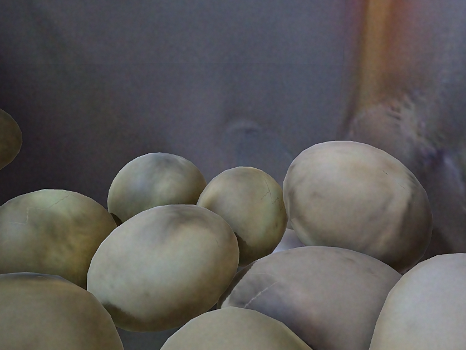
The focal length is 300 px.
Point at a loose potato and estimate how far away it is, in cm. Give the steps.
Position in the image: (388, 204)
Opposite edges: (284, 179), (433, 223)
Size in pixels = √((433 - 284)² + (223 - 179)²) = 155 px
Actual size ≈ 4.2 cm
Depth = focal length · actual size / size in pixels = 300 · 4.2 / 155 = 8.1 cm
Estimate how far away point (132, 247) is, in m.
0.065
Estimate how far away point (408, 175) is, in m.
0.081
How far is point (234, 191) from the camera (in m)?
0.088
